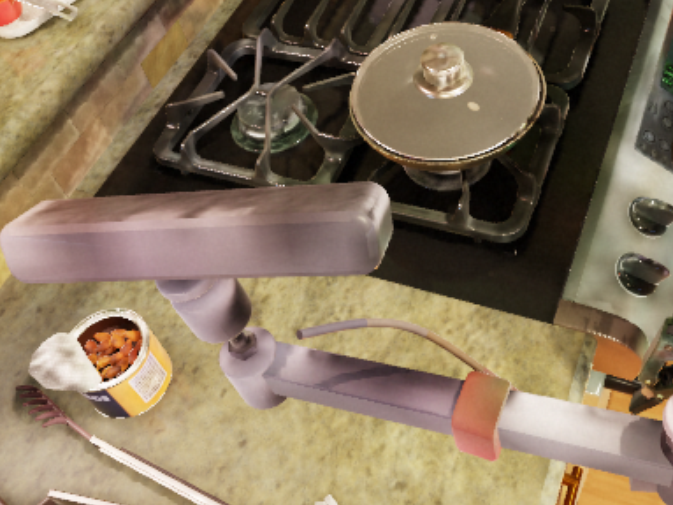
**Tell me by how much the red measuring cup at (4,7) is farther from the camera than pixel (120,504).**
16.6 cm.

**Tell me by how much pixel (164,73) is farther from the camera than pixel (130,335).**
30.3 cm.

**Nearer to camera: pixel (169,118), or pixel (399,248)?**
Pixel (399,248).

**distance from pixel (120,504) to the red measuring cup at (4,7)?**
53.8 cm.

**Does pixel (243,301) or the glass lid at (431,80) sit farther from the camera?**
The glass lid at (431,80).

